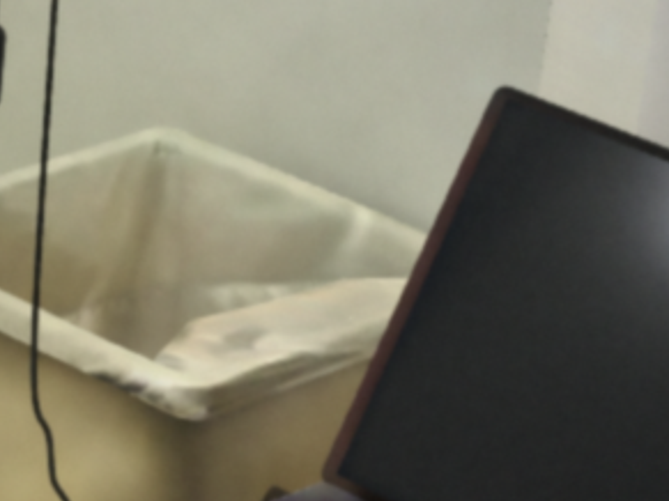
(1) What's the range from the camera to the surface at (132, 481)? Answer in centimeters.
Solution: ~291 centimetres
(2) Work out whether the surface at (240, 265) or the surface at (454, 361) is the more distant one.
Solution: The surface at (240, 265)
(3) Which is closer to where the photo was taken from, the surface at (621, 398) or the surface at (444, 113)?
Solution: The surface at (621, 398)
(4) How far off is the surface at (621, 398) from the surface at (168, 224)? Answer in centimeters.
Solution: ~141 centimetres
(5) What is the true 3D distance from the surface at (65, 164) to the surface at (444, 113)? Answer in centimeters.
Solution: ~33 centimetres
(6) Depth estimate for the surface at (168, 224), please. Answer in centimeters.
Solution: ~331 centimetres
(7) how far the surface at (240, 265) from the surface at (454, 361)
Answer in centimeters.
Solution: ~128 centimetres
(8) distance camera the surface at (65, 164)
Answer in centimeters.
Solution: ~321 centimetres
